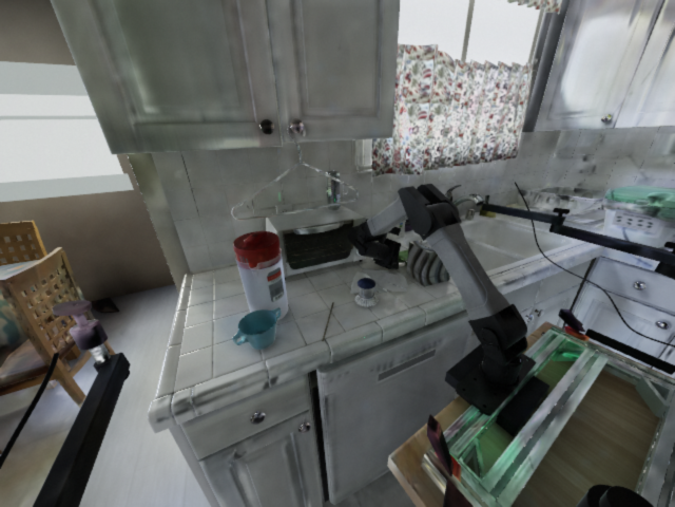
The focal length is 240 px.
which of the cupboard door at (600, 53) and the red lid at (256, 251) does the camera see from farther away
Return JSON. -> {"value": "cupboard door"}
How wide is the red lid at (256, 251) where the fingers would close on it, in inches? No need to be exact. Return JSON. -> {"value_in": 4}
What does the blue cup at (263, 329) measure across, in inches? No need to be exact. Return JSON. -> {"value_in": 4}
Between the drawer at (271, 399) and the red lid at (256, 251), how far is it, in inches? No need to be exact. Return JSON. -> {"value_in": 15}
